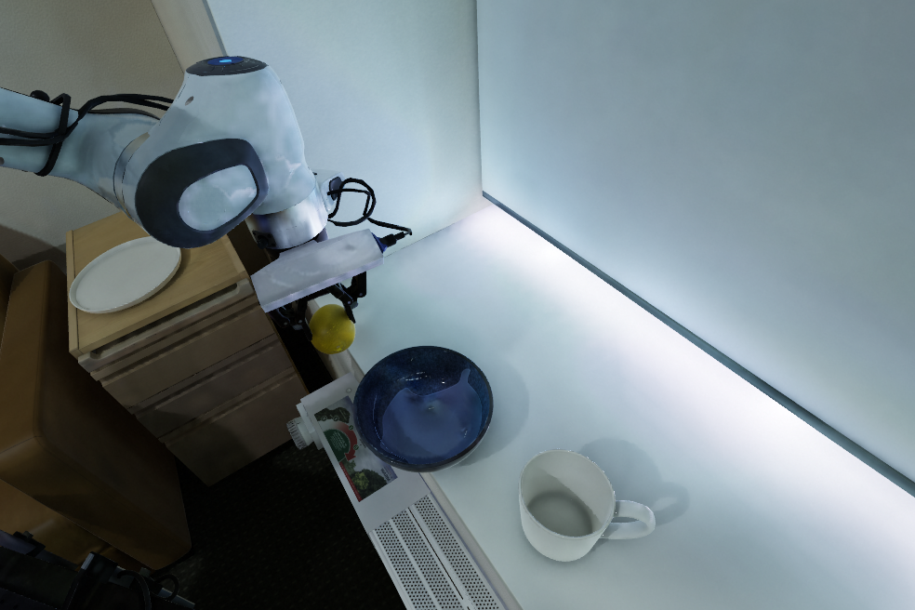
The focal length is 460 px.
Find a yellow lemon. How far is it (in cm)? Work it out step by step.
Position in the image: (336, 332)
Endpoints: (318, 309), (344, 350)
Size in the image = sqrt((344 - 318)^2 + (350 - 309)^2) = 49 px
Physical size ≈ 6.7 cm
Distance = focal length * physical size / size in the image = 460 * 6.7 / 49 = 62.9 cm
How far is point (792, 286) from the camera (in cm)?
48.4
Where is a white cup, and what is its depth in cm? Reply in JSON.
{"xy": [562, 519], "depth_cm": 53.2}
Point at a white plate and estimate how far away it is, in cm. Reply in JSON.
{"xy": [108, 282], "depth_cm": 110.2}
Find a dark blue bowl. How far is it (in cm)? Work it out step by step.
Position in the image: (411, 412)
Endpoints: (362, 377), (483, 438)
Size in the image = sqrt((483 - 362)^2 + (438 - 377)^2) = 136 px
Physical size ≈ 18.5 cm
Distance = focal length * physical size / size in the image = 460 * 18.5 / 136 = 62.6 cm
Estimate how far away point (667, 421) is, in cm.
60.2
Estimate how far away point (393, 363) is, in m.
0.674
